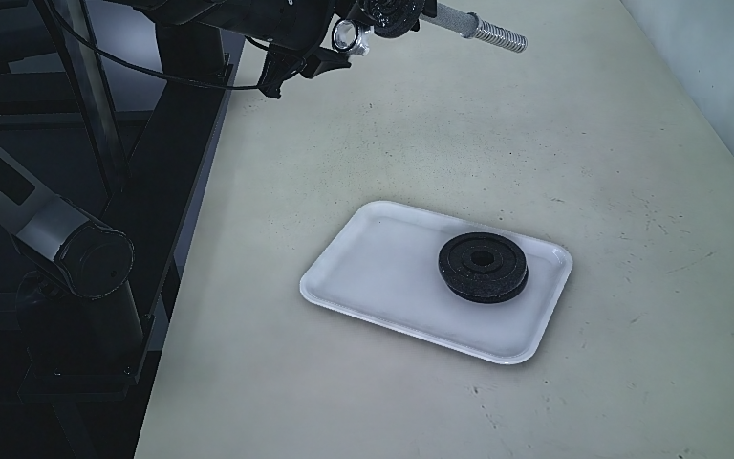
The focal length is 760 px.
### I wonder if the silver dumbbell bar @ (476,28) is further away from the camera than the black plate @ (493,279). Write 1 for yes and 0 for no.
1

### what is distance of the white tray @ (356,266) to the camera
86.5 cm

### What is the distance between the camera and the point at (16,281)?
85.9 cm

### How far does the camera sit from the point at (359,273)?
85.5 cm

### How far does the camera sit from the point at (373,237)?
90.5 cm

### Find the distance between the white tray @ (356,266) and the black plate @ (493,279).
15.9 cm

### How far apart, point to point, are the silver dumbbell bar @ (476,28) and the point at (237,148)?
37.1 cm

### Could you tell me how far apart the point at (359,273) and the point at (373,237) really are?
6.5 cm

